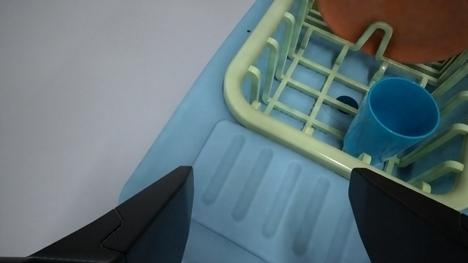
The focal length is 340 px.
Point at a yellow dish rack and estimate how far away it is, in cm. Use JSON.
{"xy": [248, 116], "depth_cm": 17.1}
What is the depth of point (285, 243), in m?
0.149
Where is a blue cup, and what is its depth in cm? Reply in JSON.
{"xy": [392, 115], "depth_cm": 22.4}
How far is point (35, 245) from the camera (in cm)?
23.5
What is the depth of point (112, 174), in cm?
26.3
